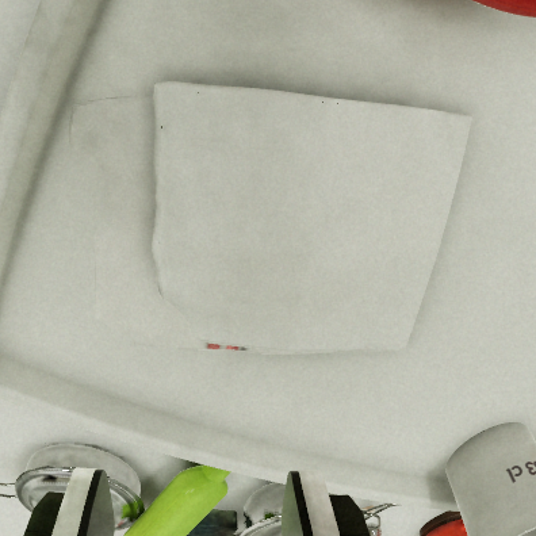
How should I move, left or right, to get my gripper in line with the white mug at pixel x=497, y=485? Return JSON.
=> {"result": "right"}
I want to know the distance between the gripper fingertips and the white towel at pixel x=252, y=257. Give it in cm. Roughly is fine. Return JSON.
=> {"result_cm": 14}
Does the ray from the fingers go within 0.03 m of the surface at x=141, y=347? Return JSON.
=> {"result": false}
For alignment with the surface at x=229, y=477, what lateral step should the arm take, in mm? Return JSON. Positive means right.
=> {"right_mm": 19}
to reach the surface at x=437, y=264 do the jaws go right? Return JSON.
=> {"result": true}
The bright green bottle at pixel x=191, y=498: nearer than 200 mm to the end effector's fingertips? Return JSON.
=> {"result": false}
